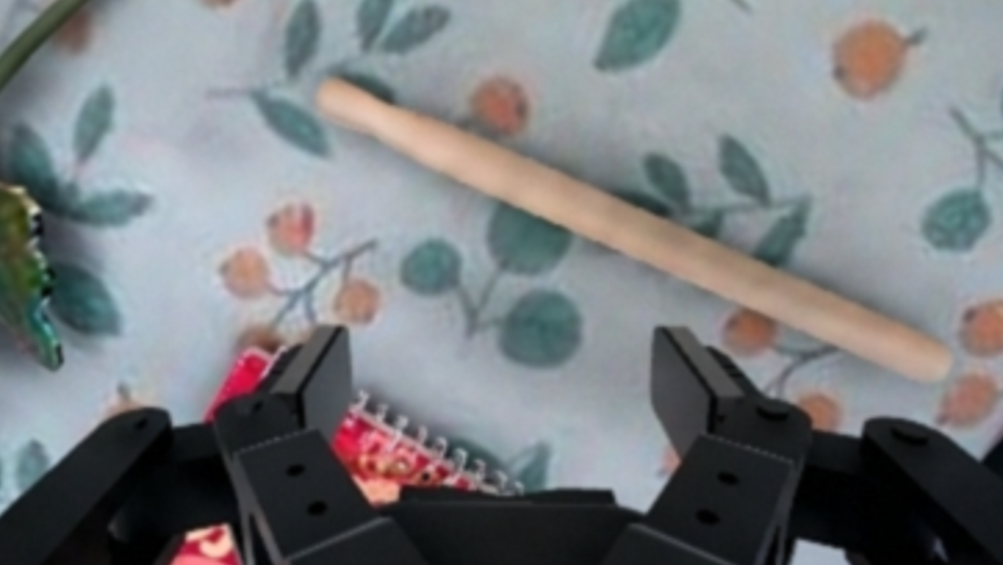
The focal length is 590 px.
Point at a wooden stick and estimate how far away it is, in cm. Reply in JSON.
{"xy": [674, 247], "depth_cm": 19.9}
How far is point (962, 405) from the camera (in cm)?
22.0
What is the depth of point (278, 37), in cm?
21.1
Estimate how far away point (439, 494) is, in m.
0.09
